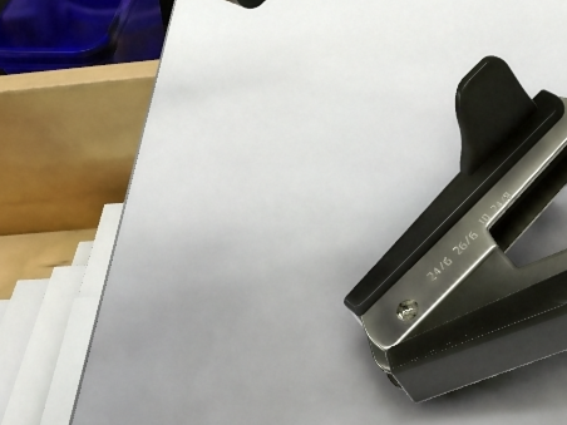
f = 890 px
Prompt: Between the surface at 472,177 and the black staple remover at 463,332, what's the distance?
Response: approx. 1.2 in

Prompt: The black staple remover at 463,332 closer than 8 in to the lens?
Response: yes

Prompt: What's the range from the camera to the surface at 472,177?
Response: approx. 5.9 in

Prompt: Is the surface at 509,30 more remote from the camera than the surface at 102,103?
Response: no

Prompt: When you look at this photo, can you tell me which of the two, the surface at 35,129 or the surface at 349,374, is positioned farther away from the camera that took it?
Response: the surface at 35,129

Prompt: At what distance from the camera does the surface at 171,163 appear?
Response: approx. 7.8 in

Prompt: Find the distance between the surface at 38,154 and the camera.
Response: approx. 15.4 in

